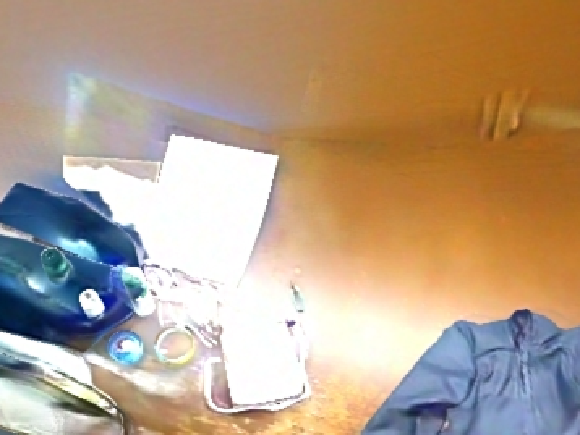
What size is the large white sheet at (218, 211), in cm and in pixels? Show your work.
Physical size: about 30.2 cm
Opposite edges: (155, 195), (260, 223)
Size in pixels = sqrt((260 - 155)^2 + (223 - 195)^2) = 109 px
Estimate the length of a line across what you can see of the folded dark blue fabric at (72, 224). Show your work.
Physical size: about 14.0 cm
Opposite edges: (62, 249), (82, 200)
Size in pixels = sqrt((82 - 62)^2 + (249 - 200)^2) = 53 px
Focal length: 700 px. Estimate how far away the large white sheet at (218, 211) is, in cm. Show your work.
Depth = focal length * physical size / size in pixels = 700 * 30.2 / 109 = 193.9 cm
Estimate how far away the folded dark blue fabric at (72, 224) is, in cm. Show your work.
Depth = focal length * physical size / size in pixels = 700 * 14.0 / 53 = 184.9 cm
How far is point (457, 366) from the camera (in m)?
1.672
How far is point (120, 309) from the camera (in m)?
1.752
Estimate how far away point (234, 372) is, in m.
1.673
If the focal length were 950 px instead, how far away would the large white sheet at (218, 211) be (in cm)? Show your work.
Depth = focal length * physical size / size in pixels = 950 * 30.2 / 109 = 263.2 cm
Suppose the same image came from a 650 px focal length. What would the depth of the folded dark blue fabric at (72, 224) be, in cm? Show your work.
Depth = focal length * physical size / size in pixels = 650 * 14.0 / 53 = 171.7 cm
